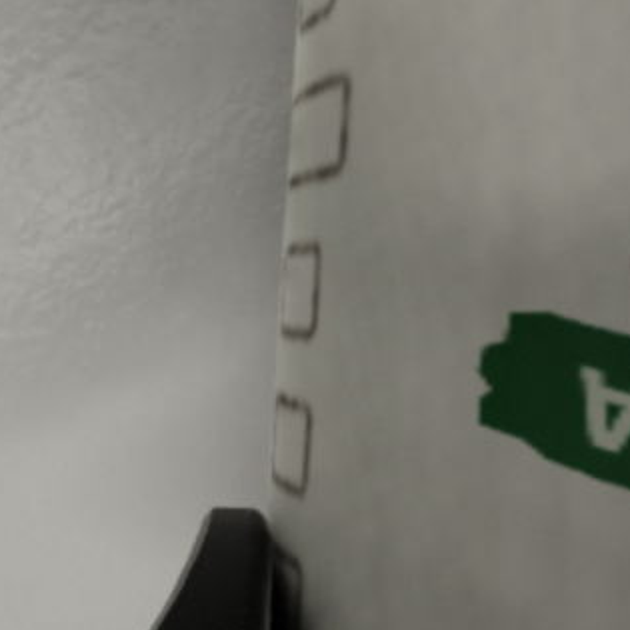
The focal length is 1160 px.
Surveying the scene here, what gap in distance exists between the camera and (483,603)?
8.3cm

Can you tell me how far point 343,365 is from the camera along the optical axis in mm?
94

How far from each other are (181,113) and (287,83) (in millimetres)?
15

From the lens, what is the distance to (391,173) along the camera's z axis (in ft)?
0.297

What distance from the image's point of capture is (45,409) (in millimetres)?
170

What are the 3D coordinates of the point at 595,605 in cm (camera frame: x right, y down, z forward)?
(1.9, 2.0, 7.9)

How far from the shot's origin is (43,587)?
181 millimetres

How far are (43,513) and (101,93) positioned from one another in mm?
66

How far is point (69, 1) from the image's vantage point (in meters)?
0.149

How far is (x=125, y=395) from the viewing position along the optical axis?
171 mm

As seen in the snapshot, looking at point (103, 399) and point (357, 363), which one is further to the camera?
point (103, 399)

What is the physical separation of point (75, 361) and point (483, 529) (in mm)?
97

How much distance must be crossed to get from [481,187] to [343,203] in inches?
0.55

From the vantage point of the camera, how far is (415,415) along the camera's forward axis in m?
0.087

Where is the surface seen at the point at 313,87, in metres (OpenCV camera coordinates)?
(0.000, -0.020, 0.102)

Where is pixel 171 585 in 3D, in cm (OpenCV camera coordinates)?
(-2.3, 4.4, 18.5)

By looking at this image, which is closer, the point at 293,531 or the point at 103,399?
the point at 293,531

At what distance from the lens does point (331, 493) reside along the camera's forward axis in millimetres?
94

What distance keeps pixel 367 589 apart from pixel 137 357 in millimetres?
86

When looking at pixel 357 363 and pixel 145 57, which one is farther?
pixel 145 57

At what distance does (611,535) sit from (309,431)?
28 millimetres
